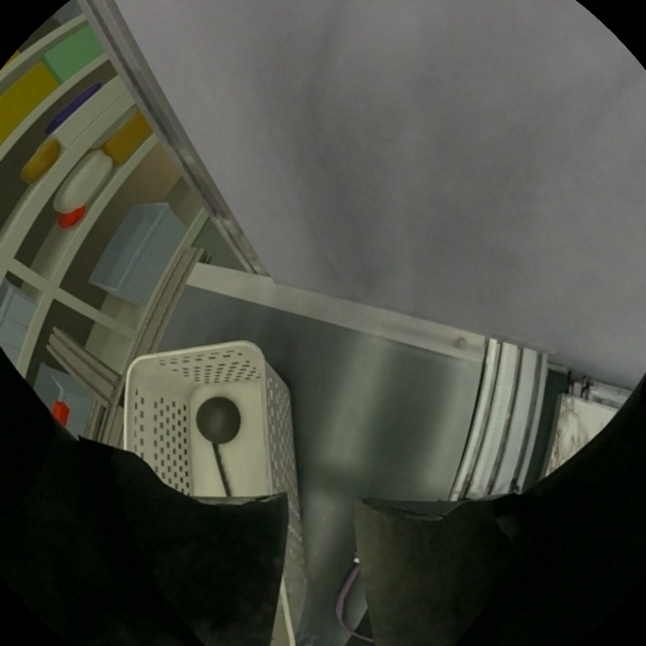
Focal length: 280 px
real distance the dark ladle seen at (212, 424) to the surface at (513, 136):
0.372 m
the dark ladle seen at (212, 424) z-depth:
0.299 m
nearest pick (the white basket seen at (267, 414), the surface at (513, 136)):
the surface at (513, 136)
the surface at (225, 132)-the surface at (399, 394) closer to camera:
the surface at (225, 132)
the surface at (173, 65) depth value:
0.113 m
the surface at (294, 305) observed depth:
0.368 m
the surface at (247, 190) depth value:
0.224 m
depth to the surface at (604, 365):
0.236 m
